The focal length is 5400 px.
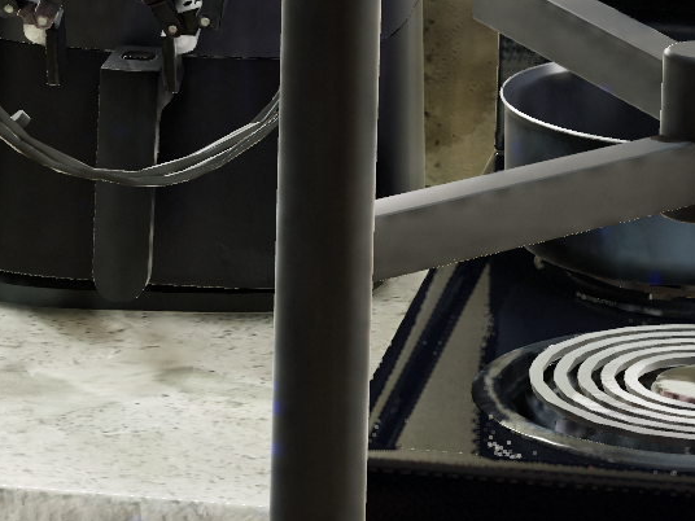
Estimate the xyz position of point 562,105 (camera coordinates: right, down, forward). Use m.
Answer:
(0.120, -0.086, 3.011)

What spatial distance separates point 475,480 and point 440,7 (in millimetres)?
716

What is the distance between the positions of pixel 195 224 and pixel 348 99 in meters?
1.112

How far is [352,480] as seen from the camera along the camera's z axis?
1945mm

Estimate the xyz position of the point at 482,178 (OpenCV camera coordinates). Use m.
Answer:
(0.050, -0.030, 1.992)

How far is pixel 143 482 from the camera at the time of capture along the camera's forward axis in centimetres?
275.0

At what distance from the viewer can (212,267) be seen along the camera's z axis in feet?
9.896

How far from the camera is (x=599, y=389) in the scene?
9.255ft

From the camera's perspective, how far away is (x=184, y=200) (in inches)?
118.43

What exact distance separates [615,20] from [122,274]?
0.861m

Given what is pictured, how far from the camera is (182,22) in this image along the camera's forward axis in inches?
114.12

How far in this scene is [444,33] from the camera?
3.265 m

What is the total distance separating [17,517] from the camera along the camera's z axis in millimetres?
2740

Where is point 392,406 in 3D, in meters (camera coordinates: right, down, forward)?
(0.022, 0.073, 2.686)

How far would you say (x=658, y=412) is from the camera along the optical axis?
106.17 inches

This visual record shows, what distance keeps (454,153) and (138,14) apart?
0.357 meters
